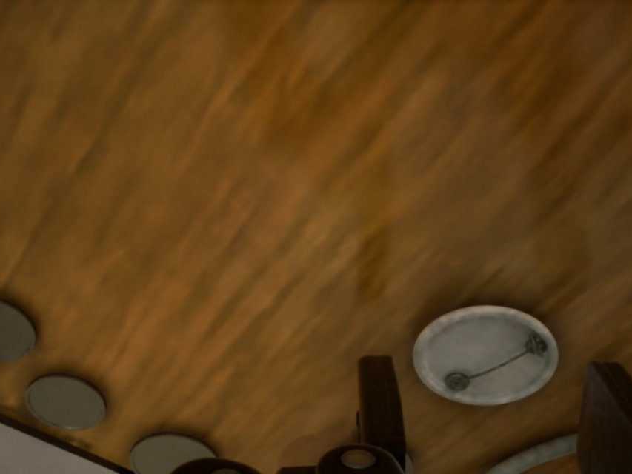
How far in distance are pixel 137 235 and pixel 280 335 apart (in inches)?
1.47

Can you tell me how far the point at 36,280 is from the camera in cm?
17.3

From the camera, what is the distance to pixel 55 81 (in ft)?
0.48

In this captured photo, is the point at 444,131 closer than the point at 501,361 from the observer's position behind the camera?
Yes

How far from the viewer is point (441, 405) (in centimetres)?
19.0

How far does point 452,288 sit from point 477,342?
0.01 metres

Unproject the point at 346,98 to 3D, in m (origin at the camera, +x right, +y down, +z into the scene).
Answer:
(0.005, -0.023, 0.145)

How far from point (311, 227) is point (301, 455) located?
0.154 ft

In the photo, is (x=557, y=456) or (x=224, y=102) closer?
(x=224, y=102)

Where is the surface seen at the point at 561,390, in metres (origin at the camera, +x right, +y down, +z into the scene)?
(0.053, 0.033, 0.186)

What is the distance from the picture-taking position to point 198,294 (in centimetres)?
17.3

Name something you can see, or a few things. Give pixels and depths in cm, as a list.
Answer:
- round whitish disc (523, 352): 16.9 cm
- coin (81, 398): 19.1 cm

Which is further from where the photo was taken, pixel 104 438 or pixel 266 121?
pixel 104 438

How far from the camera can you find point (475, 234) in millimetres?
161

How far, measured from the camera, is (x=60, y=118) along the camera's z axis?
150mm

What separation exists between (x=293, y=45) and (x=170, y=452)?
10.8cm

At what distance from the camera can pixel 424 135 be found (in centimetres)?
14.8

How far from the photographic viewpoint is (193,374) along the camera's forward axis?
18.8 centimetres
